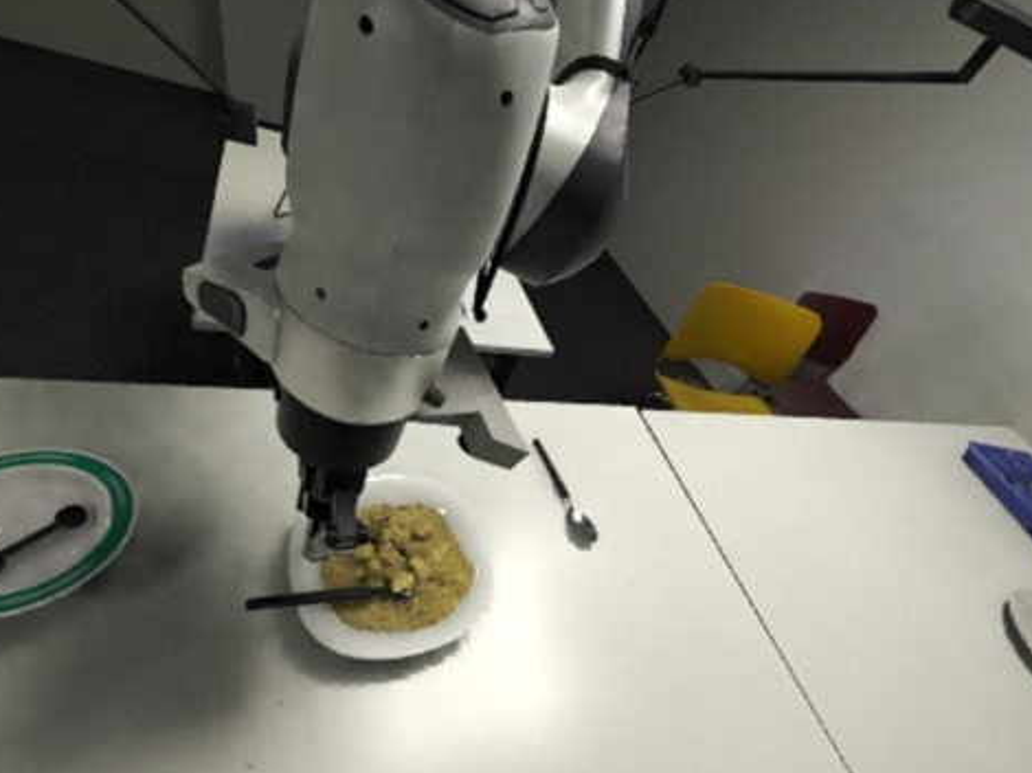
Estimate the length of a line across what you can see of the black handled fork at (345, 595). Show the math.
Actual size ≈ 16.8 cm
Edges: (246, 602), (416, 591)
Size in the image = √((416 - 246)² + (602 - 591)²) = 170 px
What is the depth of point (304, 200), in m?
0.166
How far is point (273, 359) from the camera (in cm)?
22.1
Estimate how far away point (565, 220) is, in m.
0.245
